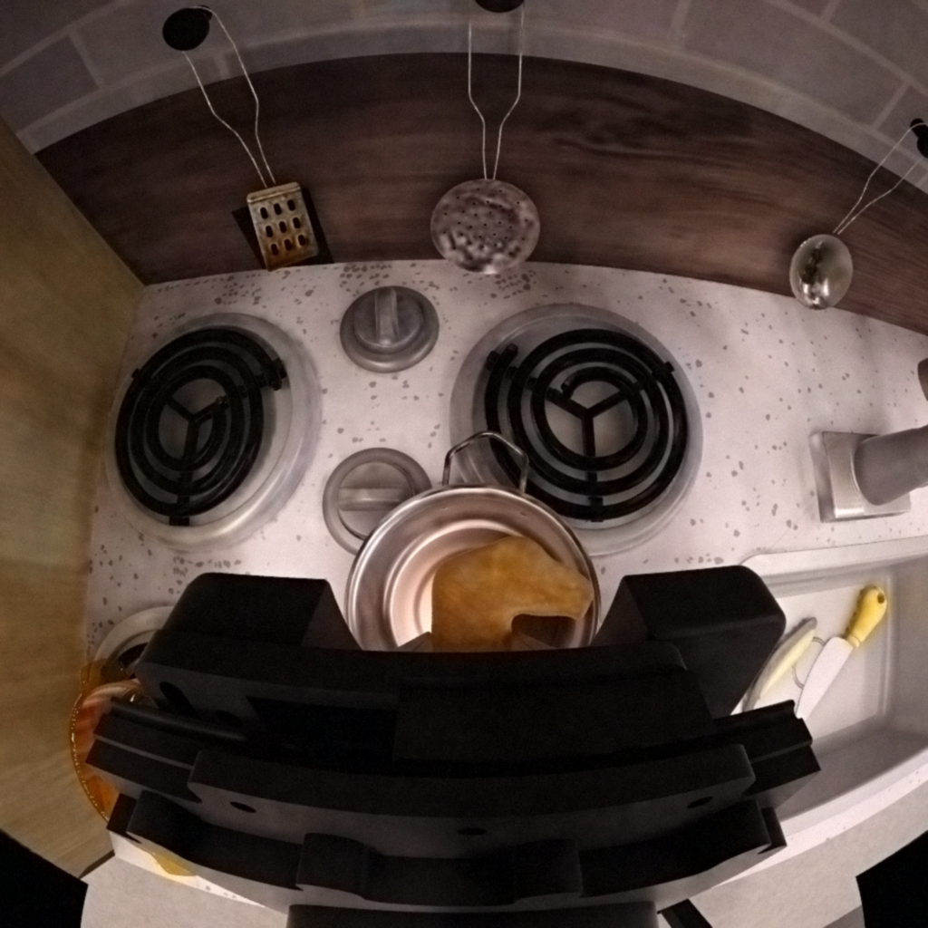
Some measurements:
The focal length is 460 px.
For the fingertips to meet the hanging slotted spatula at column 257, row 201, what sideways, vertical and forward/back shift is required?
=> 3.9 inches left; 6.0 inches up; 4.3 inches forward
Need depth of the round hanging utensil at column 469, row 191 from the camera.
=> 7.5 inches
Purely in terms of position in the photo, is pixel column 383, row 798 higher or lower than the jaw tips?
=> lower
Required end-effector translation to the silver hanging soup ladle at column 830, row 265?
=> 8.7 inches right; 5.5 inches up; 5.0 inches forward
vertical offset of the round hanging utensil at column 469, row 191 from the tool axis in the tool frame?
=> 5.9 inches up
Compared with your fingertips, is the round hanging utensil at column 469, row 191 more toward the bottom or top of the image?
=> top
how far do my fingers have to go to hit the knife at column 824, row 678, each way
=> 10.8 inches right; 5.3 inches down; 1.4 inches forward
